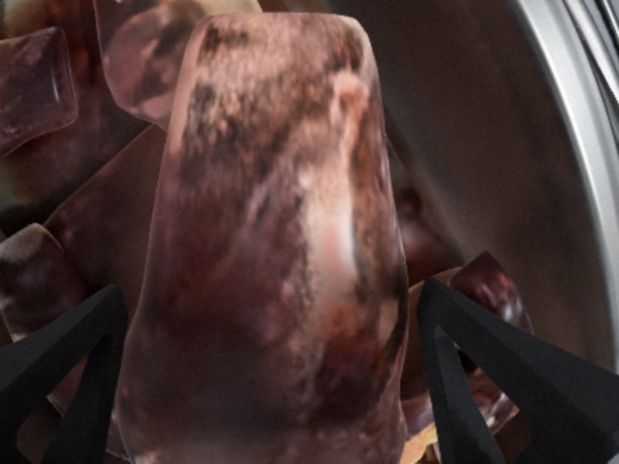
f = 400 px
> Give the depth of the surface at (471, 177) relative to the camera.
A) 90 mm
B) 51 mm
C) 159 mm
C
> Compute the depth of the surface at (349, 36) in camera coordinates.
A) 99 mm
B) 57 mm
A
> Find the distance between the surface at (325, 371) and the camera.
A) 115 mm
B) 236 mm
A
